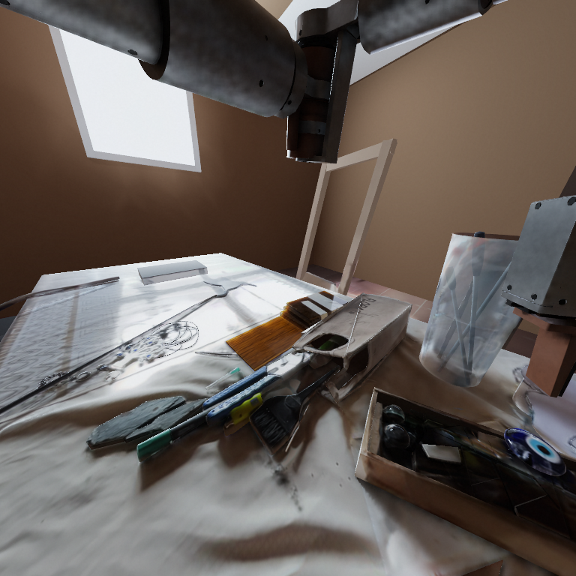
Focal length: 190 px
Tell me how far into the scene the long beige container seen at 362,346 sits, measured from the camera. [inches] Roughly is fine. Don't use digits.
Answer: eleven inches
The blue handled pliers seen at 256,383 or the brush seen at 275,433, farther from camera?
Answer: the blue handled pliers
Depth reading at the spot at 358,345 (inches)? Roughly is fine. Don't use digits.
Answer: eleven inches
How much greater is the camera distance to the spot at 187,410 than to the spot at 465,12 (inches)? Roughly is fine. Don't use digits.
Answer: five inches
